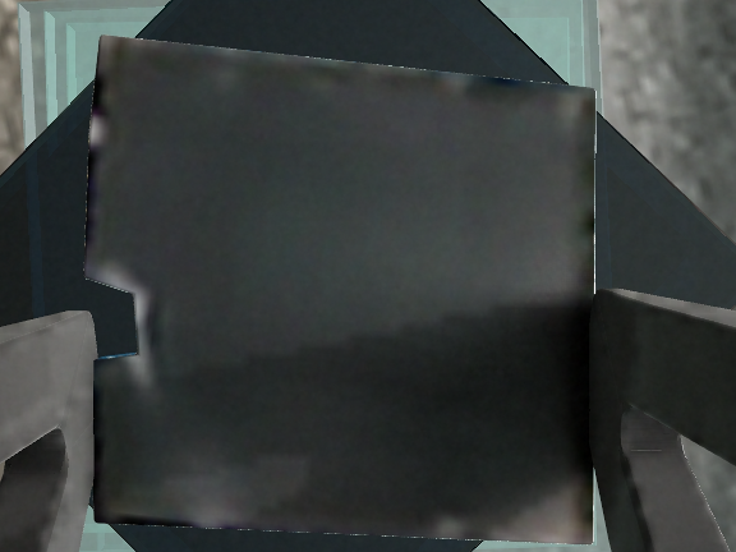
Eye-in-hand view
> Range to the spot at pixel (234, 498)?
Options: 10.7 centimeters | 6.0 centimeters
10.7 centimeters
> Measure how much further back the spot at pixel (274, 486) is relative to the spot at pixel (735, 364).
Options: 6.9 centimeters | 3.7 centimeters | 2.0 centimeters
3.7 centimeters
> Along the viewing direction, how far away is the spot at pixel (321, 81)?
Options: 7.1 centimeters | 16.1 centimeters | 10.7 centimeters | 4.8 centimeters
10.7 centimeters
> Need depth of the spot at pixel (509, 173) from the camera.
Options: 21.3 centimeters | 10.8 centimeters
10.8 centimeters
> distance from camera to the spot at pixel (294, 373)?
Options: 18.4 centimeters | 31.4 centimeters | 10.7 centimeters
10.7 centimeters
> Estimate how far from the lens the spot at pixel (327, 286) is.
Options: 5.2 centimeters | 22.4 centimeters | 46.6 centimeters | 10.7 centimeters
10.7 centimeters
